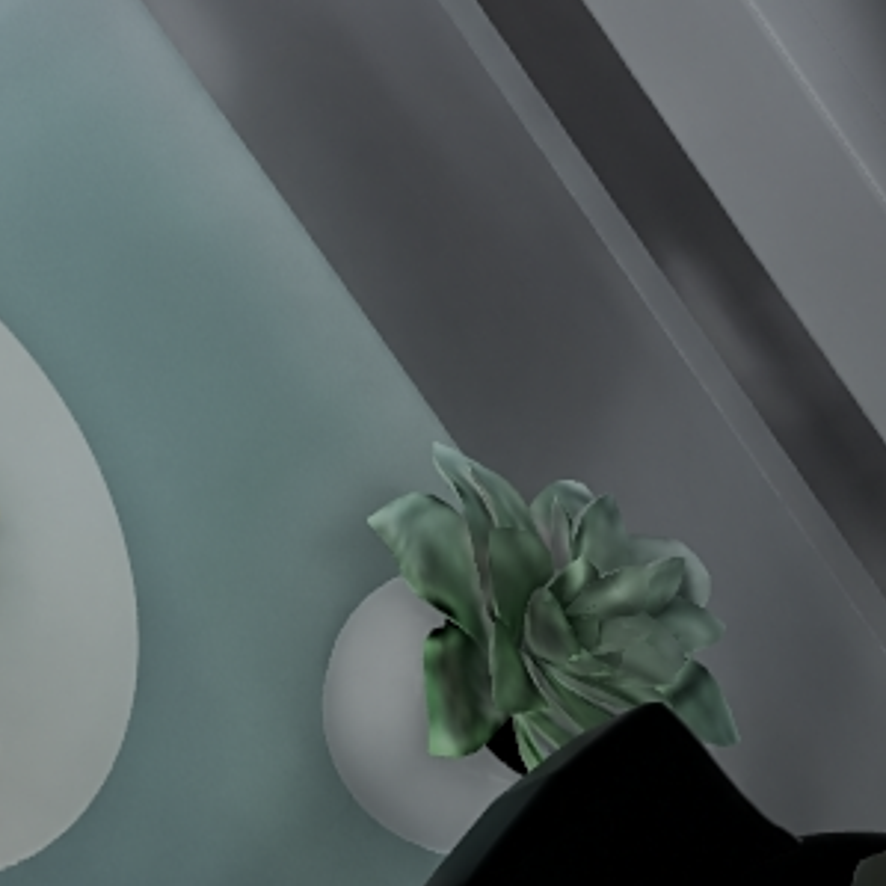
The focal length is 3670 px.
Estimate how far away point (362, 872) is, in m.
0.83
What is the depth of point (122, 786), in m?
0.80
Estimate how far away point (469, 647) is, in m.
0.82
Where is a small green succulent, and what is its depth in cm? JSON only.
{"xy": [520, 677], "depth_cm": 80.3}
